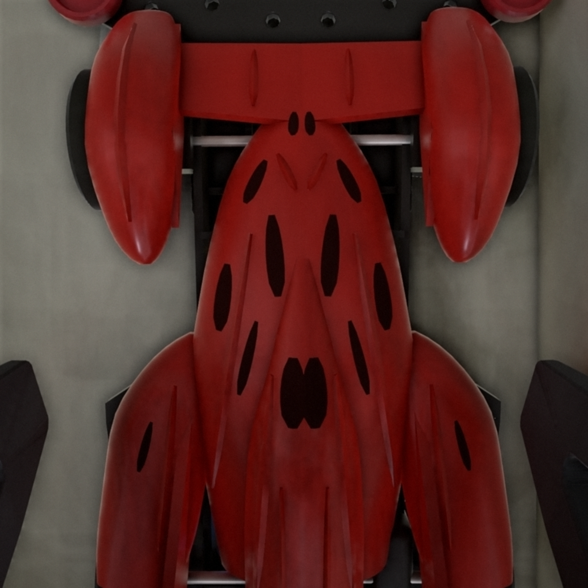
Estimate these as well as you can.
In camera coordinates, the spot at column 89, row 16 has a depth of 10 centimetres.
In camera coordinates, the red toy car at pixel column 293, row 458 has a depth of 9 centimetres.
In camera coordinates, the spot at column 195, row 394 has a depth of 10 centimetres.
